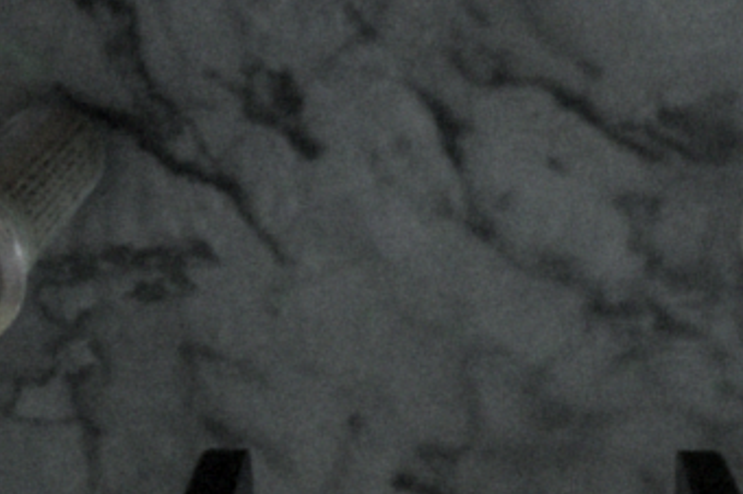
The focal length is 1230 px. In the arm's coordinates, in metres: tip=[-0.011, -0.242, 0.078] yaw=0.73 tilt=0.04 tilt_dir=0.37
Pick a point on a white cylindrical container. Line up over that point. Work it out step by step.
White cylindrical container: pixel (49, 156)
Where the gripper would land: (439, 164)
Error right in the image: about -0.095 m
Error up in the image: about 0.015 m
Image right, in the arm's axes = (cos(yaw), sin(yaw)) = (cos(0.73), sin(0.73)) = (0.745, 0.667)
Image up, in the arm's axes = (-sin(yaw), cos(yaw)) = (-0.667, 0.745)
Move = error right * image right + error up * image up = -0.095 * (0.745, 0.667) + 0.015 * (-0.667, 0.745) = (-0.081, -0.052) m
Target = tip + move = (-0.011, -0.242) + (-0.081, -0.052) = (-0.092, -0.294) m
Distance to move = sqrt((-0.081)^2 + (-0.052)^2) = 0.096 m
Lined up to begin with (within 0.02 m)? 0.096 >= 0.02, so no
